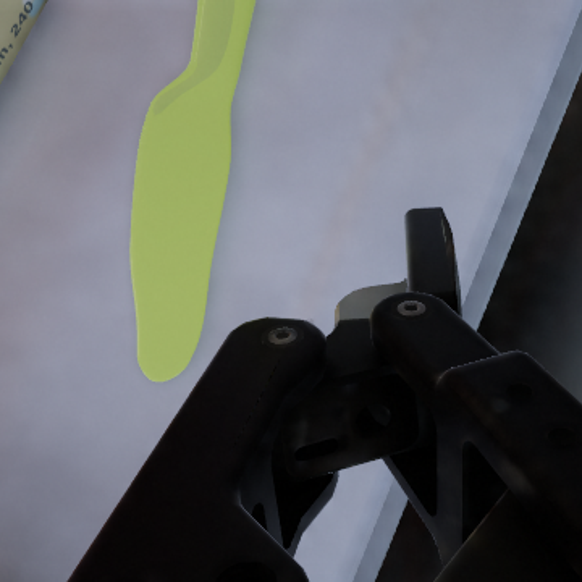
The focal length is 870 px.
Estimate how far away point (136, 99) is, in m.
0.24
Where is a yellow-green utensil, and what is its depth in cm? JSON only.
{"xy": [164, 225], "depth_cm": 23.5}
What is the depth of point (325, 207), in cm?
23.9
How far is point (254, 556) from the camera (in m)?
0.08
